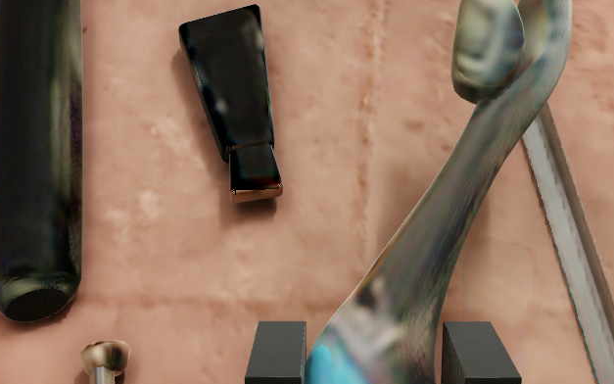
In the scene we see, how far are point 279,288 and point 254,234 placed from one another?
0.01 meters

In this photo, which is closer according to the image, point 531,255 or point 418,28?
point 531,255

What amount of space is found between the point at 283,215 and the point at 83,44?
6.8 centimetres

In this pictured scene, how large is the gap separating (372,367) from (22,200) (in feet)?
0.26

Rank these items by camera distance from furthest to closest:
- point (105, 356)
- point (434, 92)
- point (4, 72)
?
point (434, 92)
point (4, 72)
point (105, 356)

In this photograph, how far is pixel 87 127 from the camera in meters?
0.17

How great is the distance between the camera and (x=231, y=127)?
0.16 metres

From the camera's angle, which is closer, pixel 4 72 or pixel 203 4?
pixel 4 72

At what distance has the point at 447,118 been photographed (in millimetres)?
177

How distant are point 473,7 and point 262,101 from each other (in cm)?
5.2

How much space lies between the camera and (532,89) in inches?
5.37

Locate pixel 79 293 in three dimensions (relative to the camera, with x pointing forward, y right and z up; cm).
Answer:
(14.5, -4.6, -2.1)

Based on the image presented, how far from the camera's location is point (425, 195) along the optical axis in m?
0.13

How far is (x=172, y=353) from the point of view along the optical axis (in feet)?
0.46

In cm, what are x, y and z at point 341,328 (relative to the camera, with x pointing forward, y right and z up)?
(11.3, 0.6, -2.2)

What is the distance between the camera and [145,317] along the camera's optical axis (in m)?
0.14

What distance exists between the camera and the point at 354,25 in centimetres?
18.9

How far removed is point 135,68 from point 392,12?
2.78 inches

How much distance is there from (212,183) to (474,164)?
0.06m

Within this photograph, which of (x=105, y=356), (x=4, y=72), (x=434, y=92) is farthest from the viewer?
(x=434, y=92)

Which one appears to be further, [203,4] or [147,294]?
[203,4]

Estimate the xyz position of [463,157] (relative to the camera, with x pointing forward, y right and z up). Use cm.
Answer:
(12.8, 2.9, 0.6)

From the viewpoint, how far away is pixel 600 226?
0.17 metres
